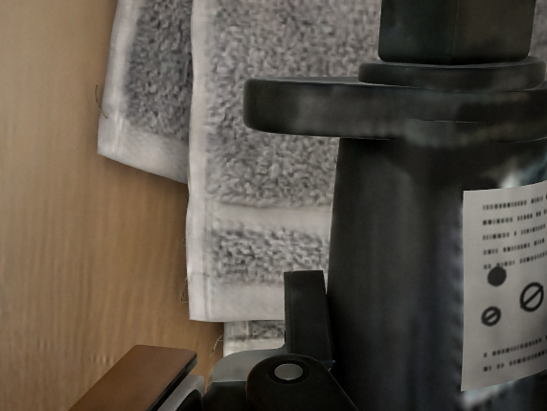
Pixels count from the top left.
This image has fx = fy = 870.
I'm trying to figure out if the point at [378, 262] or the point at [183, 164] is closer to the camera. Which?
In this photo, of the point at [378, 262] and the point at [183, 164], the one closer to the camera is the point at [378, 262].
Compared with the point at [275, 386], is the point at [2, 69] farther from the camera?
yes
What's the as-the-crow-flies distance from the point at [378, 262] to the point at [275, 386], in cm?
The vector from the point at [378, 262] to the point at [275, 386] has a length of 3.1 cm.
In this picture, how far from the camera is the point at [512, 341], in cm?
The point at [512, 341] appears at a camera distance of 14.1 cm.
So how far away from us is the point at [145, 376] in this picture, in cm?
The point at [145, 376] has a depth from the camera of 11.3 cm.
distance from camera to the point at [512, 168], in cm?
In this image, the depth of the point at [512, 168] is roughly 13.7 cm.
